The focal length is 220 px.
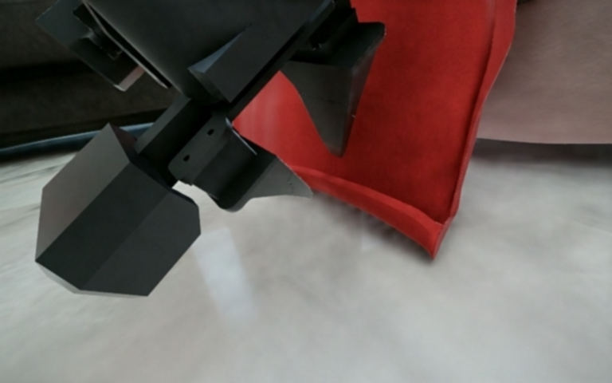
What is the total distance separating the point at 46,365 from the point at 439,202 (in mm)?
210

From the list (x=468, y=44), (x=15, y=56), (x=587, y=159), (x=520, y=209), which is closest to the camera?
(x=468, y=44)

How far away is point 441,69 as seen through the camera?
12.5 cm

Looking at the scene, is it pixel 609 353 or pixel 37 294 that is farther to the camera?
pixel 37 294

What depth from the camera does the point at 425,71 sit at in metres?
0.13

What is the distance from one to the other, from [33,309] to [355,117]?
23.3cm

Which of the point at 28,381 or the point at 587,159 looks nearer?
the point at 28,381

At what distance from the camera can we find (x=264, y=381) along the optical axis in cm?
8.1

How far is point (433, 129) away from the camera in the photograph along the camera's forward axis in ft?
0.42

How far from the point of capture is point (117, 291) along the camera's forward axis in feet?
0.21

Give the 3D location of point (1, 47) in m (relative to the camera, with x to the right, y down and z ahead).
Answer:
(-0.690, -0.327, 0.503)

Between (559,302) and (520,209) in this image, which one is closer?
(559,302)

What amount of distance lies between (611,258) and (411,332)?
10.8 centimetres

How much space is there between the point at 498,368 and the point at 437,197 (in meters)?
0.08

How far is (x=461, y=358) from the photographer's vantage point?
3.12 inches

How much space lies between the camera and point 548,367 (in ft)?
0.24

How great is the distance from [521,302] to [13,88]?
39.16 inches

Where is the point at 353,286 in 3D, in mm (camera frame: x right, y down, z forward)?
(24, 48, 113)

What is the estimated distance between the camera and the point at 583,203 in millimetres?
145

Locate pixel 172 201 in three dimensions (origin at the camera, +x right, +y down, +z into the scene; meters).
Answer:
(-0.039, 0.003, 0.064)

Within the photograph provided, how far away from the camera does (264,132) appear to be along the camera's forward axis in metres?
0.28

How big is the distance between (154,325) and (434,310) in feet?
0.43

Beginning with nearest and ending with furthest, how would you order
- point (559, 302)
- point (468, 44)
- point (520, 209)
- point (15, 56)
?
point (559, 302) < point (468, 44) < point (520, 209) < point (15, 56)
